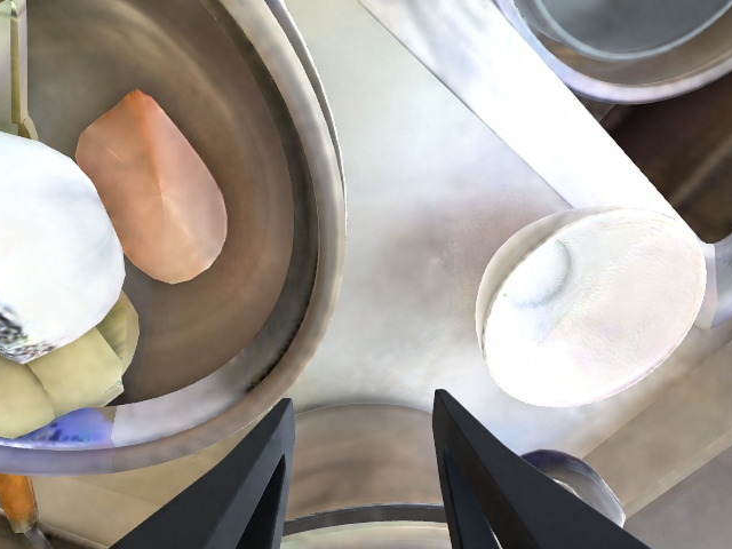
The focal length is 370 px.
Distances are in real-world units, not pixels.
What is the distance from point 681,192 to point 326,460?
376mm

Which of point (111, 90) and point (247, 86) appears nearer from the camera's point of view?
point (247, 86)

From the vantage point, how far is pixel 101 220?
7.08 inches

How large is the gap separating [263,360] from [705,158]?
40.6 centimetres

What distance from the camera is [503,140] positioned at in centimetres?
23.3

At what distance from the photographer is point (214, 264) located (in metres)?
0.242

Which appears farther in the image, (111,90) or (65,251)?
(111,90)

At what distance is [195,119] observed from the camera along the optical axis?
209 mm

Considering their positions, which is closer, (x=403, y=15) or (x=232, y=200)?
(x=403, y=15)

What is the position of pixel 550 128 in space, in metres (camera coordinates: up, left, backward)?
(0.093, -0.117, -0.233)

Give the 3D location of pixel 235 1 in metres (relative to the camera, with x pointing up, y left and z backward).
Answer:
(0.083, 0.040, -0.113)

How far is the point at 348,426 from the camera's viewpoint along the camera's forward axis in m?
0.281

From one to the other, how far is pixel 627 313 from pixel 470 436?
0.774 ft

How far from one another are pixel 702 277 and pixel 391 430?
220 mm

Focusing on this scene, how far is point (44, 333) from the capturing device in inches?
6.89

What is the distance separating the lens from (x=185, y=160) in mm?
195

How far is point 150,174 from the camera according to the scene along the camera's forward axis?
0.187m
